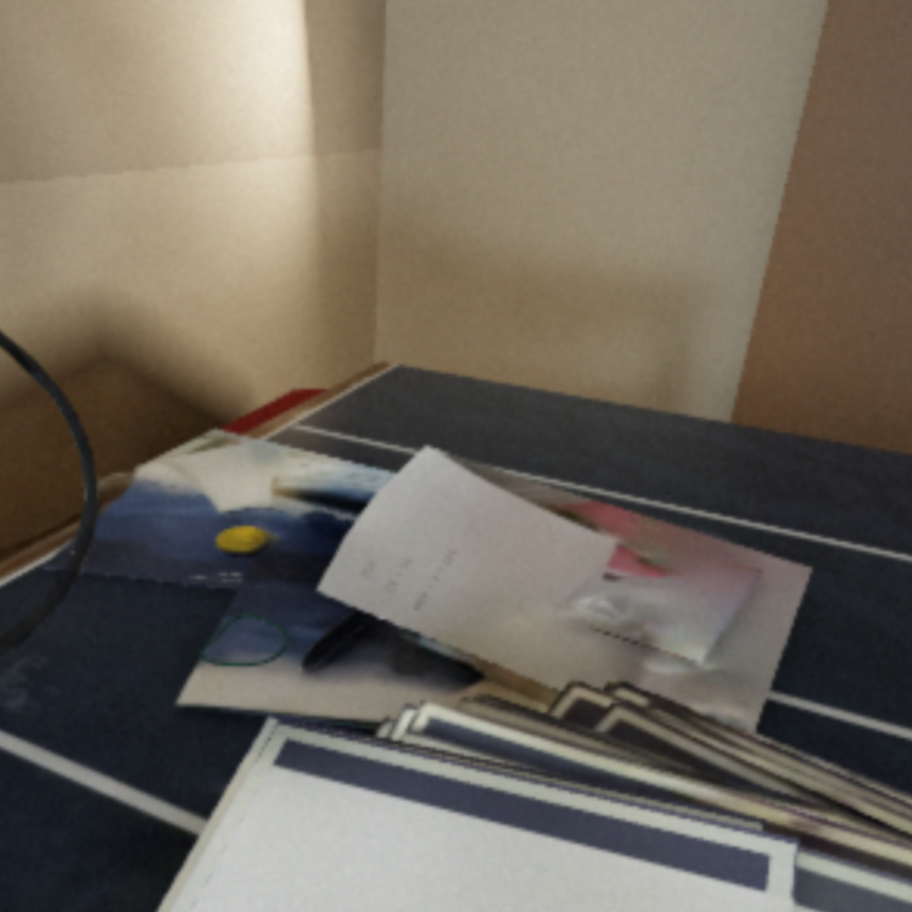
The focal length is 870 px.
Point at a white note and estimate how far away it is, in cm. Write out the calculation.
Location: (474, 577)
Endpoints: (355, 524), (780, 659)
Span in the image = √((780 - 355)² + (659 - 524)²) = 446 px
True span ≈ 22.8 cm
Depth = focal length × true span / span in the image = 870 × 22.8 / 446 = 44.5 cm
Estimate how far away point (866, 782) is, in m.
0.25
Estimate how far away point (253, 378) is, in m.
2.27
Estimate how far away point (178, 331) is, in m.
1.95
